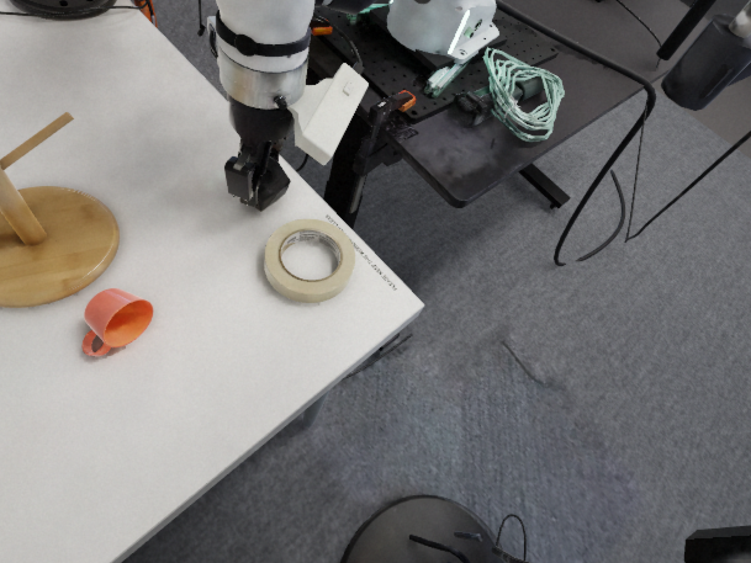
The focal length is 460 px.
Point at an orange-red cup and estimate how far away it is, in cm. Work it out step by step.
Location: (126, 312)
Edges: (116, 347), (120, 289)
Span in the image = √((120 - 116)² + (347 - 289)²) = 58 px
Physical span ≈ 6.2 cm
Distance = focal length · physical span / span in the image = 460 · 6.2 / 58 = 49.2 cm
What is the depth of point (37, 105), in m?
0.652
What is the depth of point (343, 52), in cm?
78.6
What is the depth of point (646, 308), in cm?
171.5
